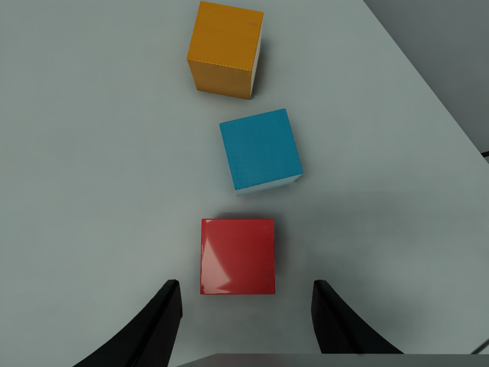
**Find the true width of the orange block seen at (226, 42).**
Just about 4.2 centimetres.

